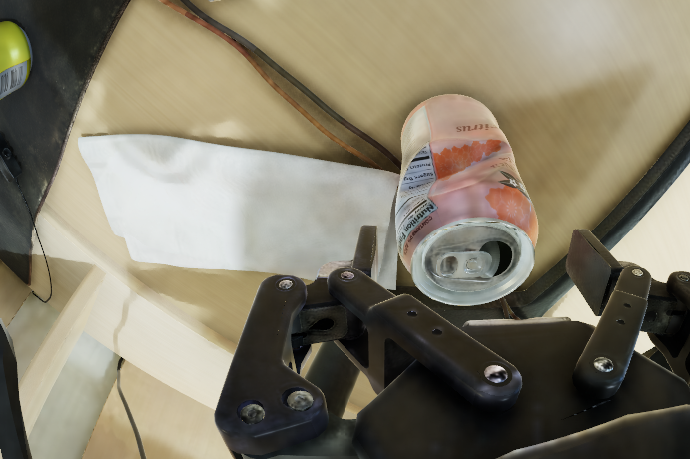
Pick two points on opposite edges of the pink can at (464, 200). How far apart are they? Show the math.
True size ≈ 6.0 cm
Opposite edges: (396, 200), (530, 200)
Apparent size = 530 - 396 = 134 px
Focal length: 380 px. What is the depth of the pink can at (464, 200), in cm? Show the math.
Depth = focal length × true size / apparent size = 380 × 6.0 / 134 = 17.0 cm
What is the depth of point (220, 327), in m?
0.401
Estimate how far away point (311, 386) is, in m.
0.071
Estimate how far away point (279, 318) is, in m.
0.091
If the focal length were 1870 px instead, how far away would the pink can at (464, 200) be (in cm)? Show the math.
Depth = focal length × true size / apparent size = 1870 × 6.0 / 134 = 83.7 cm
